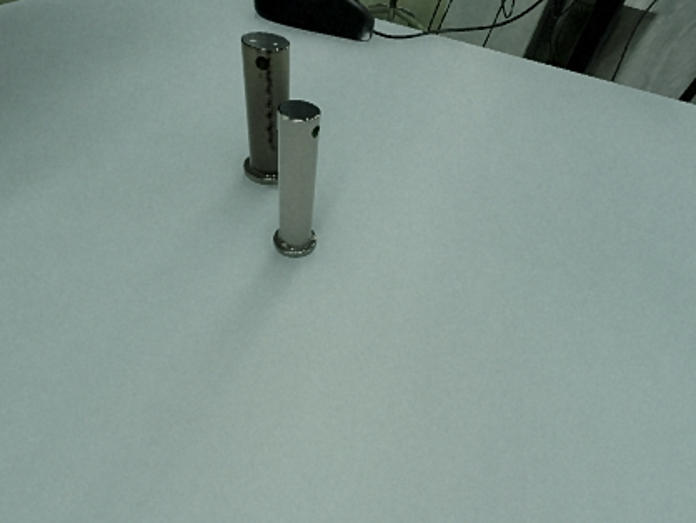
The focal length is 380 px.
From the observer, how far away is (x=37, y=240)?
158mm

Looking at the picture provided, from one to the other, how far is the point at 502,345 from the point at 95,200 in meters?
0.186

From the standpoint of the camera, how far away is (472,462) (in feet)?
0.396

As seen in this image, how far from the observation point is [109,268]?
153 millimetres

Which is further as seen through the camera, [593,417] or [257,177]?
[257,177]

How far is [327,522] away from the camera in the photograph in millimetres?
108

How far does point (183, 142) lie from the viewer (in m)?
0.213

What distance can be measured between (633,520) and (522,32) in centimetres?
190.1

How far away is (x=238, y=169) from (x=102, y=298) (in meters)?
0.091

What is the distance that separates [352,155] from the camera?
22.5 cm

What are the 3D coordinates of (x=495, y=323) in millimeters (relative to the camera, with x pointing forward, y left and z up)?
(156, -63, -26)

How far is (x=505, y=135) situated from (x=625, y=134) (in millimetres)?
124

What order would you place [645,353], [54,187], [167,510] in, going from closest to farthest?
[167,510]
[645,353]
[54,187]

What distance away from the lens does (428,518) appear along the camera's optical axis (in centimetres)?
11.0

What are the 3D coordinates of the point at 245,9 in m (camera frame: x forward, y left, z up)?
(0.368, 0.098, 0.250)

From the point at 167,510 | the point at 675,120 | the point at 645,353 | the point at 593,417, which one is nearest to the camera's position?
the point at 167,510

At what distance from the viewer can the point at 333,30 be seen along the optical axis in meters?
0.346

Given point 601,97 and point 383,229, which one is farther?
point 601,97

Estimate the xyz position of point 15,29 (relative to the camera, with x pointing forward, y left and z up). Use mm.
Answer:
(274, 230, 164)

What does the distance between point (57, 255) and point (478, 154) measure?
9.09 inches

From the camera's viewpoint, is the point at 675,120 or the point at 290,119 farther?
the point at 675,120

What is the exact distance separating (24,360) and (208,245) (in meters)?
0.068

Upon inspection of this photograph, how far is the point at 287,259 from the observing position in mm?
167
